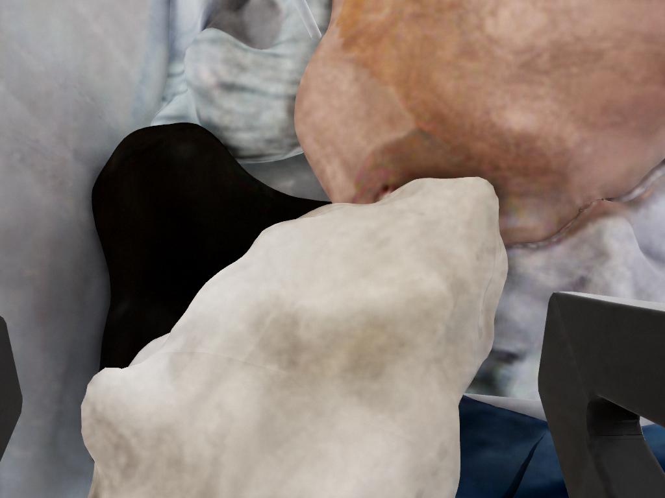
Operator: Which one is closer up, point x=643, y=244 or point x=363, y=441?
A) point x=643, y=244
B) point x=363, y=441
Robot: B
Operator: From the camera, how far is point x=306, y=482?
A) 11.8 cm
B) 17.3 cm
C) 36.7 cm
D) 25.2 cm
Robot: A
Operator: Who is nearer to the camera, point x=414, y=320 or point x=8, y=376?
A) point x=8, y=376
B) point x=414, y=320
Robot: A
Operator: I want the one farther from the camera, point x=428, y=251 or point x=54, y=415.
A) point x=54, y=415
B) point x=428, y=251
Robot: A
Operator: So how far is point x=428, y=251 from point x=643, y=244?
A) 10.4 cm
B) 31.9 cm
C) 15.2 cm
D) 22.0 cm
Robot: A
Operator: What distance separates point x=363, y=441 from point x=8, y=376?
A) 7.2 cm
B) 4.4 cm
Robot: A
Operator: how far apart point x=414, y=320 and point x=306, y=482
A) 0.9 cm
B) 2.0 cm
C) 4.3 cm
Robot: C
